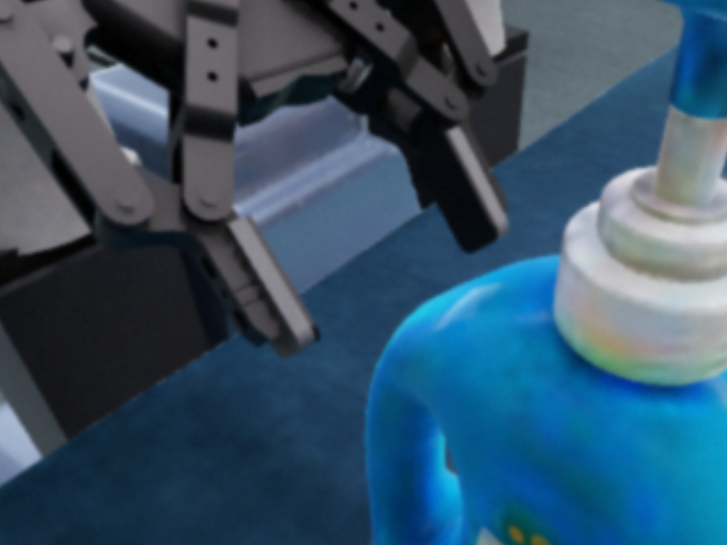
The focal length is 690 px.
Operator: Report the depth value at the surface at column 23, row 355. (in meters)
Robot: Approximately 0.555m.
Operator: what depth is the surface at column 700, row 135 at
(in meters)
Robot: Estimated at 0.096m.
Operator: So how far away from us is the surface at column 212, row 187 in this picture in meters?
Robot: It's about 0.189m away.
